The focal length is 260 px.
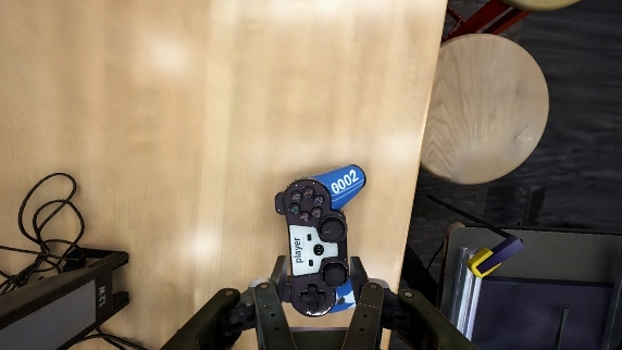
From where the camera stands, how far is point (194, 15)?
0.854 feet

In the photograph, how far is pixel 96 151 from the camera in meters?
0.28

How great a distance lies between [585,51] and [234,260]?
5.626 ft

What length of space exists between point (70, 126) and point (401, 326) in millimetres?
362

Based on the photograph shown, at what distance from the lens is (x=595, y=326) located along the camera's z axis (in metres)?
0.41

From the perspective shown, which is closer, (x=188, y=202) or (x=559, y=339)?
(x=188, y=202)

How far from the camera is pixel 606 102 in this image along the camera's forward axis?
1.16m

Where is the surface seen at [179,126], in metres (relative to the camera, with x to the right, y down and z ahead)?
(-0.139, -0.052, 0.278)

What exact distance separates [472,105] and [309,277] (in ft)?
1.76

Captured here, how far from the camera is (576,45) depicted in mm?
1125

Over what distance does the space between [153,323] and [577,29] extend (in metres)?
1.81

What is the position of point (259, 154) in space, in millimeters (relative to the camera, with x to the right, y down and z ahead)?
(-55, -22, 281)

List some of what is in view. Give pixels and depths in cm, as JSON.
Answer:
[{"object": "coiled black cable", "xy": [44, 253], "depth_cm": 27.8}]

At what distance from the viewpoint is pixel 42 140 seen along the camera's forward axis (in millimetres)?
285

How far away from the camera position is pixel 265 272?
0.993 ft

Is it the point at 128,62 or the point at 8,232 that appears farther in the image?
the point at 8,232

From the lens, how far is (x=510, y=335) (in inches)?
16.57
